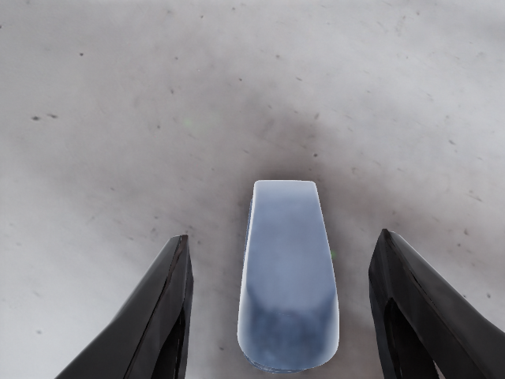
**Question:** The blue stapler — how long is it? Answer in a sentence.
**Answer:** It's about 5 cm long.

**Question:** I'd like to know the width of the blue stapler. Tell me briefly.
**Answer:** Somewhere near 2 cm.

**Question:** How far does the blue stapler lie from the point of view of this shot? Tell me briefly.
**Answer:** Depth: 9 cm.

